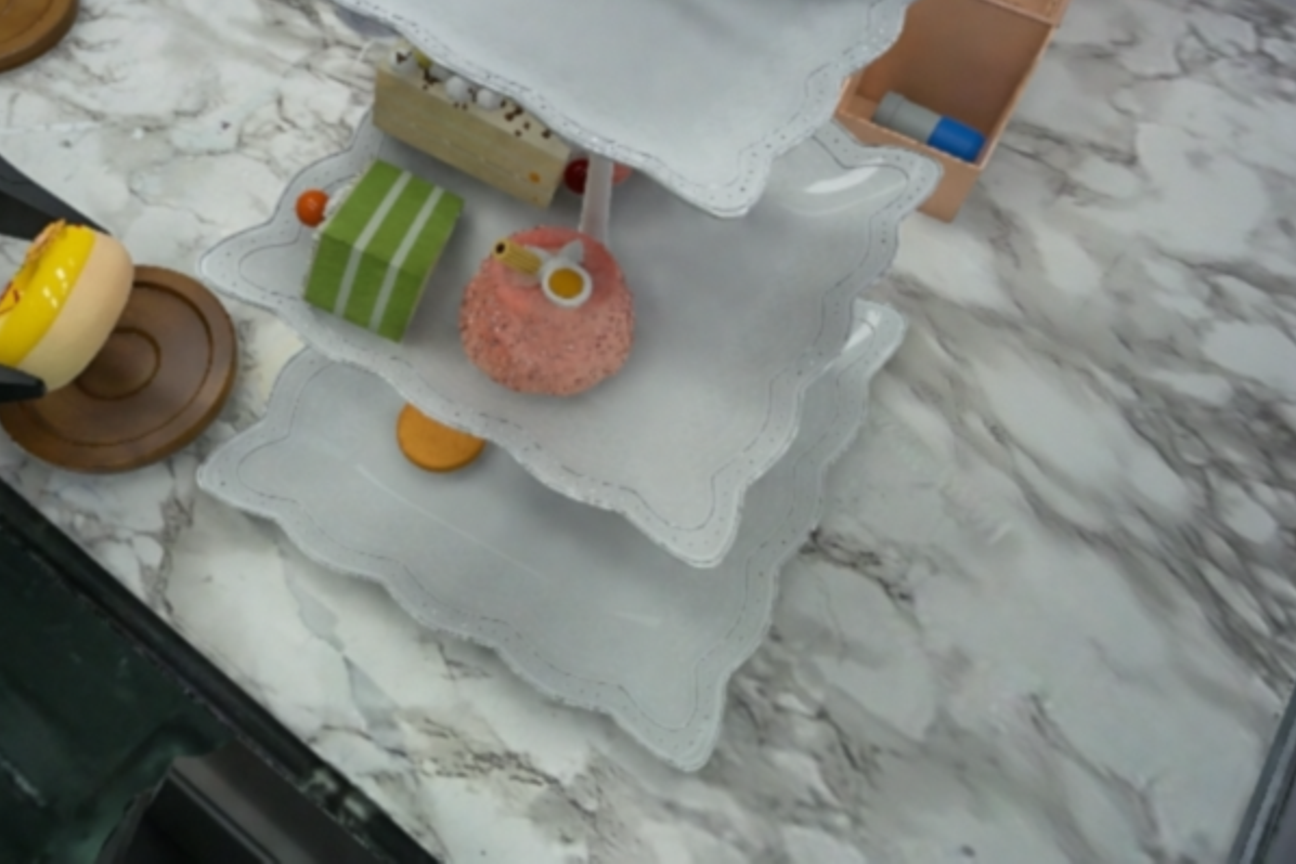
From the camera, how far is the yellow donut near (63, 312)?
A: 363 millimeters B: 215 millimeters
A
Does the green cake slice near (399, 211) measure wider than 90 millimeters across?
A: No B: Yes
A
